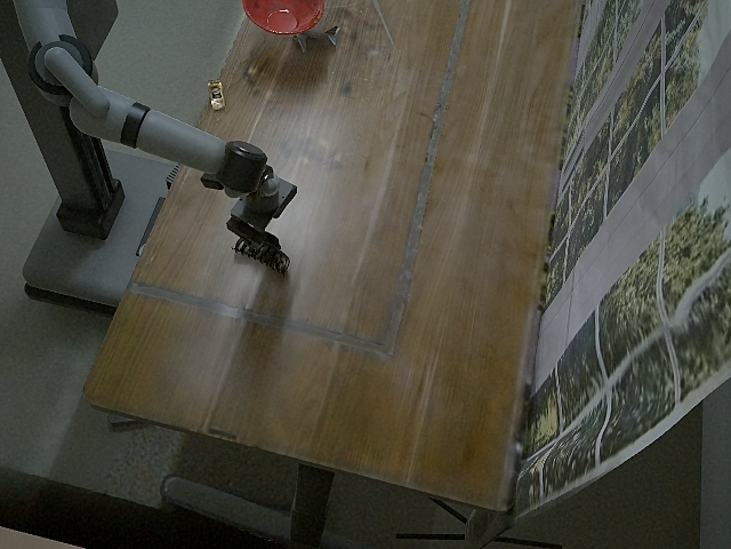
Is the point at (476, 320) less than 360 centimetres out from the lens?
Yes
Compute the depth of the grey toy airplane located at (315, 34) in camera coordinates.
175 centimetres
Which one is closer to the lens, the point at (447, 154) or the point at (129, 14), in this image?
The point at (447, 154)
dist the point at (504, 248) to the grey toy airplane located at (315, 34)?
63 centimetres
